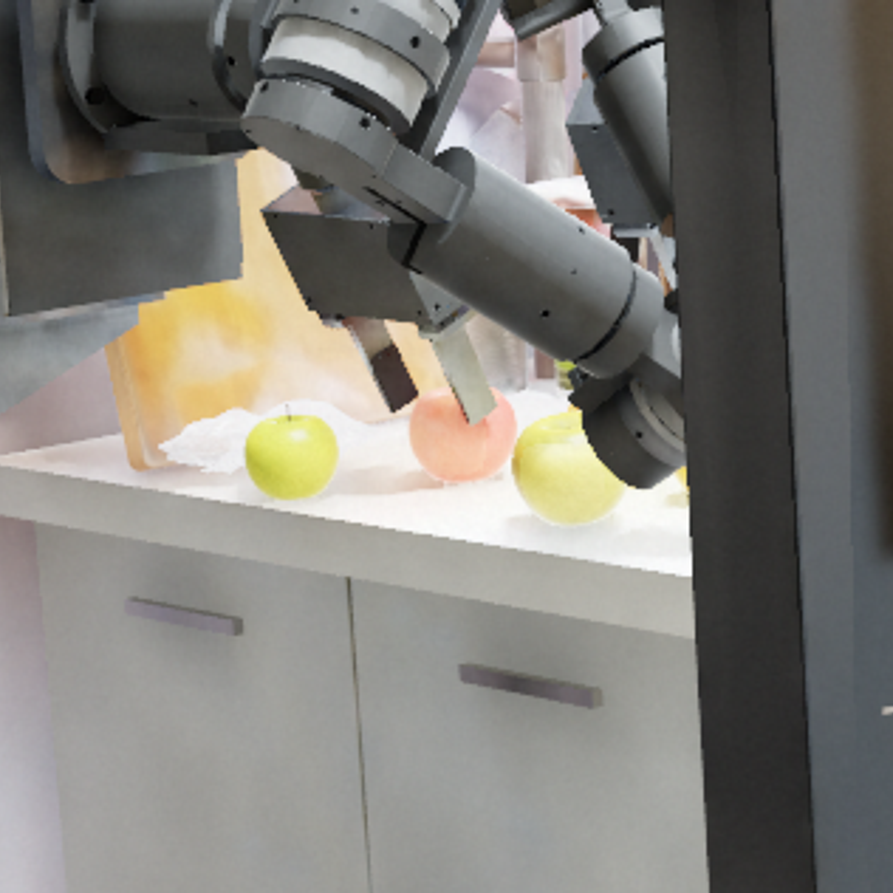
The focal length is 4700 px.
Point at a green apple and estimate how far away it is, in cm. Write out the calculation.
Pixel: (312, 464)
Edge pixels: (243, 452), (339, 452)
Span in the image = 339 - 243 = 96 px
Actual span ≈ 6.6 cm
Depth = focal length * actual span / span in the image = 4700 * 6.6 / 96 = 323.1 cm
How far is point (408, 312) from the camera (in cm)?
318.5
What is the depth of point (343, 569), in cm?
319.4
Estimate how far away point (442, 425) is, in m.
3.255
